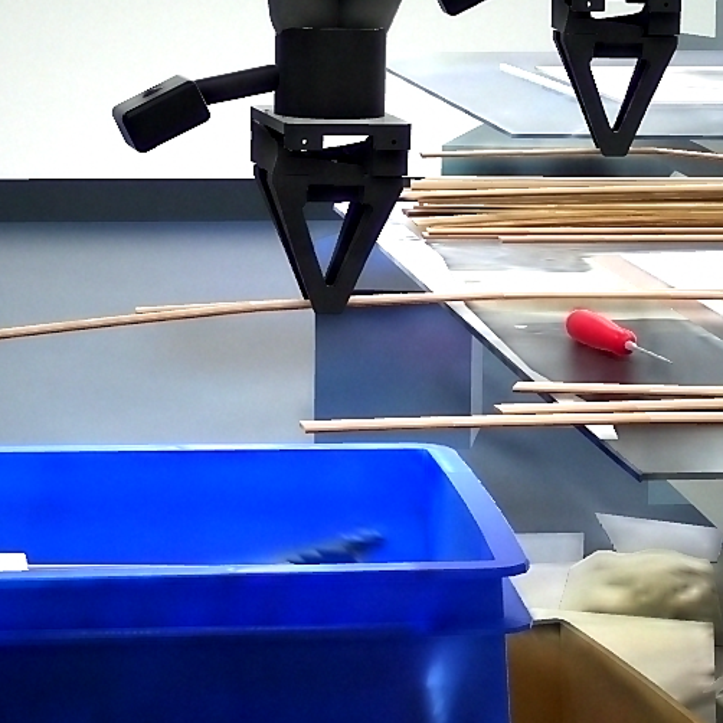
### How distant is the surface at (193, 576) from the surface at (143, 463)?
0.40 meters

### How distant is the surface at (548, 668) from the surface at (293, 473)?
0.70 meters

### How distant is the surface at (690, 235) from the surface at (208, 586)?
0.40 meters

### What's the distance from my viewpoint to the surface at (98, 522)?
2.68 meters

